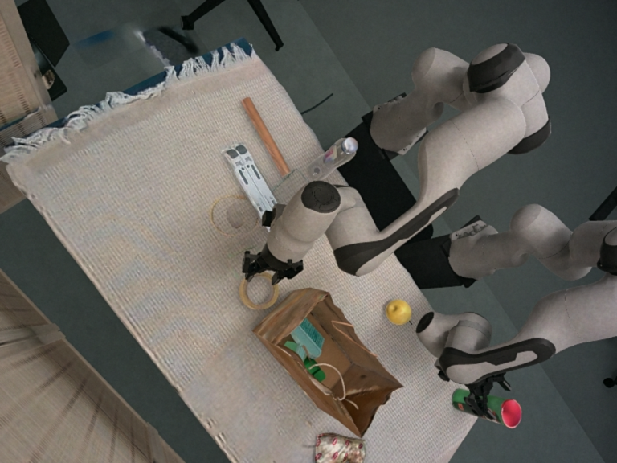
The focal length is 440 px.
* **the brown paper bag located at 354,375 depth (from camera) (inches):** 47
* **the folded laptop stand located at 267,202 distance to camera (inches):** 49
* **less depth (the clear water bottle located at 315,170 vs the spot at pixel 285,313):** spot at pixel 285,313
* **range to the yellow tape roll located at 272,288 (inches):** 47
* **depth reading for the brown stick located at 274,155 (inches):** 50
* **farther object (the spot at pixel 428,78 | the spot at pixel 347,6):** spot at pixel 347,6
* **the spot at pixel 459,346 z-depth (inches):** 40
